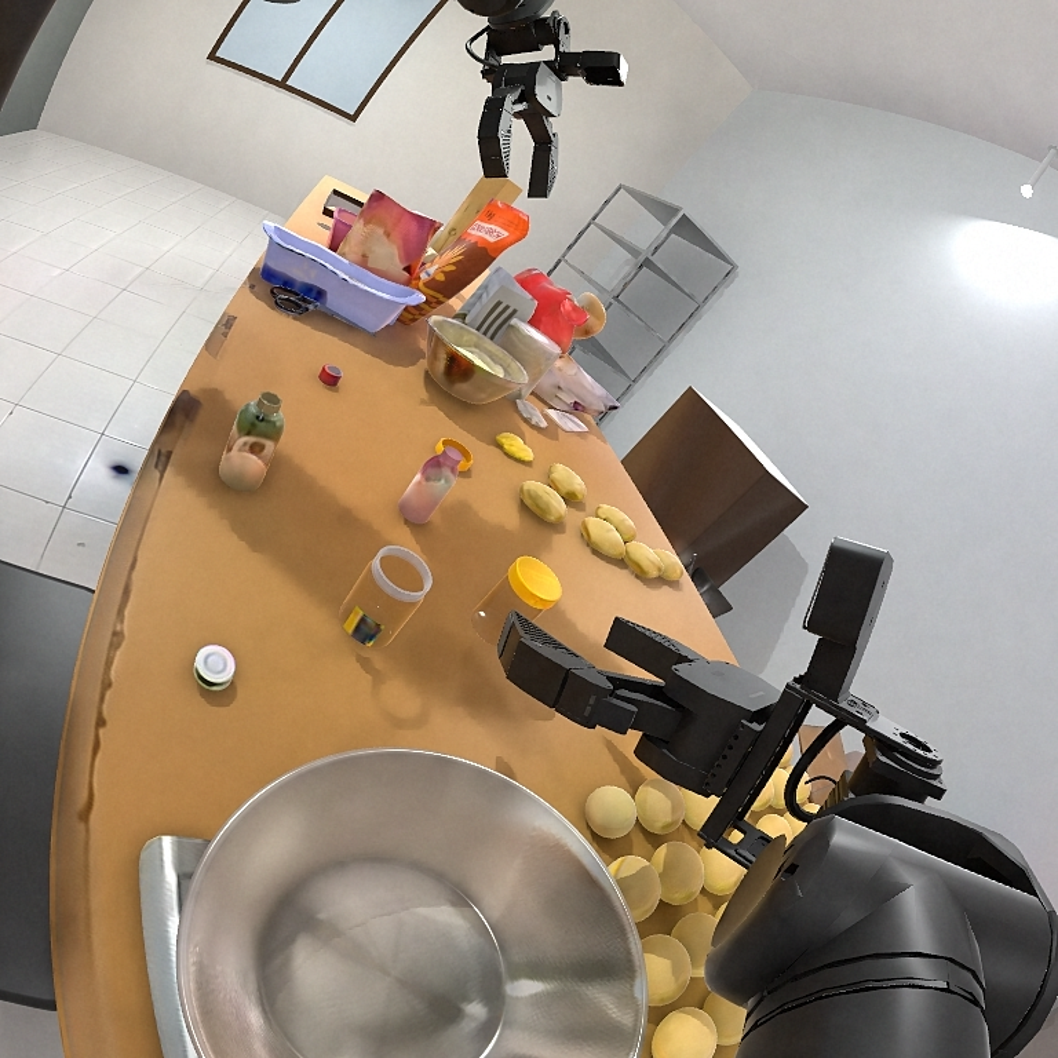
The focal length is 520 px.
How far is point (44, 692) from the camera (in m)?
0.417
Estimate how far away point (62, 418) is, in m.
0.981
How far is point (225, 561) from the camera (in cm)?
29.6
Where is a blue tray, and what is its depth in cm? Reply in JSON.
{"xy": [340, 294], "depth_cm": 63.5}
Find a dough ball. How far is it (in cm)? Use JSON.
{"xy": [615, 802], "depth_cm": 32.3}
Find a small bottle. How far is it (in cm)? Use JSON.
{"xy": [442, 466], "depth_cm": 42.7}
